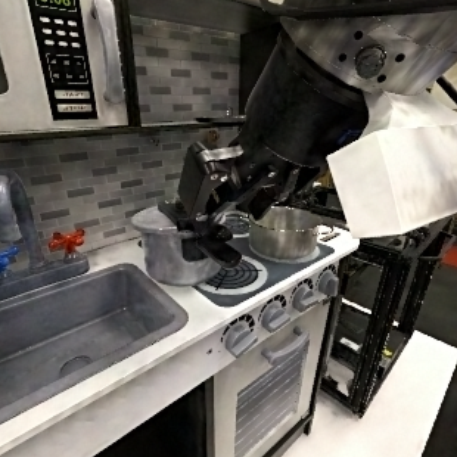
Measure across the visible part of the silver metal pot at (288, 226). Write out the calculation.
True size ≈ 12.2 cm
Edge pixels: (249, 232), (328, 232)
Size in pixels = 328 − 249 = 79 px
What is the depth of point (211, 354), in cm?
35.4
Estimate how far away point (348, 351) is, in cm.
84.4
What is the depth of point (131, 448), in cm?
60.3
